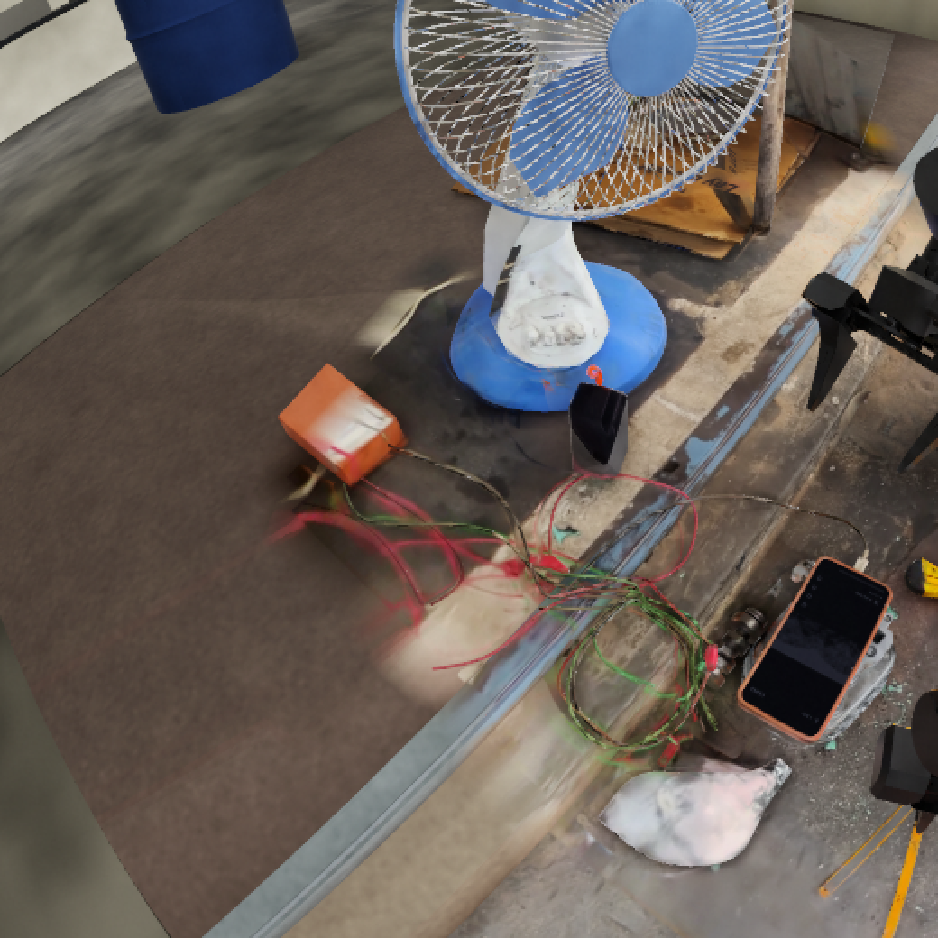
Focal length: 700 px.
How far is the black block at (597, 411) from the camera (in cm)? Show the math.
Physical size ≈ 11.2 cm
Opposite edges: (597, 366), (597, 477)
Apparent size = 477 - 366 = 111 px
Depth = focal length * physical size / apparent size = 700 * 11.2 / 111 = 70.6 cm
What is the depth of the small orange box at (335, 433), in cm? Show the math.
Physical size ≈ 9.7 cm
Opposite edges: (315, 458), (367, 395)
Apparent size = sqrt((367 - 315)^2 + (458 - 395)^2) = 82 px
Depth = focal length * physical size / apparent size = 700 * 9.7 / 82 = 82.8 cm
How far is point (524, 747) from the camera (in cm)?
58.5
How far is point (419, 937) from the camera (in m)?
0.485
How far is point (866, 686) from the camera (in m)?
0.550
